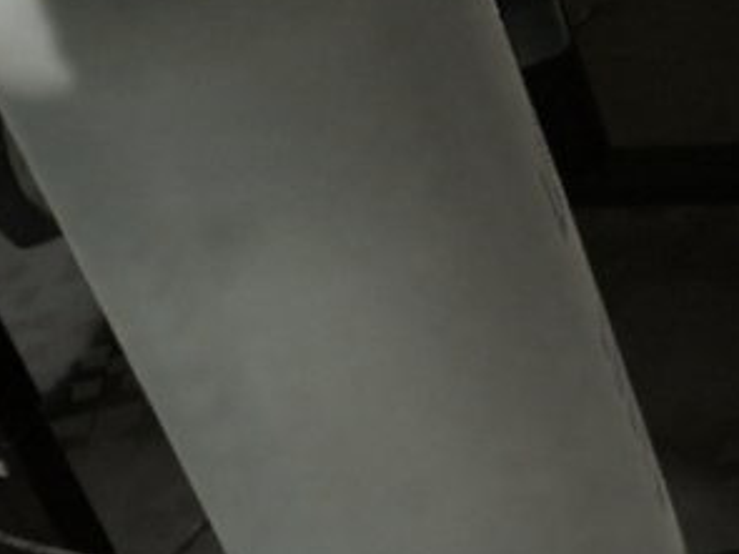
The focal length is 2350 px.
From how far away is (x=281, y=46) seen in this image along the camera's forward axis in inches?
8.60

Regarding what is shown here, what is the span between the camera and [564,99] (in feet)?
6.662

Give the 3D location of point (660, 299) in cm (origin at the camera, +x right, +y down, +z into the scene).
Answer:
(25.0, 1.9, 202.8)

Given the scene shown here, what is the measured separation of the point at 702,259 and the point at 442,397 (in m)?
1.833

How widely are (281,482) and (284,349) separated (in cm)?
1.7

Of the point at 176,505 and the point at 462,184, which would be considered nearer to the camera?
the point at 462,184

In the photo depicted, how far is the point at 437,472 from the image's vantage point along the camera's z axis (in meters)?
0.247

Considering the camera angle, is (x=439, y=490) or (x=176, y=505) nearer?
(x=439, y=490)

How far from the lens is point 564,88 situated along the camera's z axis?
2.023 meters

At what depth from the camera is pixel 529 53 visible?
0.280m

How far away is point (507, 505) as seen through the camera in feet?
0.825

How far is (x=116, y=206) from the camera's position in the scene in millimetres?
227

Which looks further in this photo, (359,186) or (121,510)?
(121,510)

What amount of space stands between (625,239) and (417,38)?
190.4 centimetres

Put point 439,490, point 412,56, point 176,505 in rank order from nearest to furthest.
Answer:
point 412,56 < point 439,490 < point 176,505

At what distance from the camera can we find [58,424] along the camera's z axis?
7.137 feet

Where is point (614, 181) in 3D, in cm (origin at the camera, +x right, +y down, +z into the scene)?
(21.4, -8.3, 205.2)

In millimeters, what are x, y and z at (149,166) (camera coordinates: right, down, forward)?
(-21, -11, 224)

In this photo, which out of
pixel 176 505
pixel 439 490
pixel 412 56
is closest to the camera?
pixel 412 56

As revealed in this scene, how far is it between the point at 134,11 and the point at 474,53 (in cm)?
3.5

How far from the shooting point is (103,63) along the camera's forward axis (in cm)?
22.0
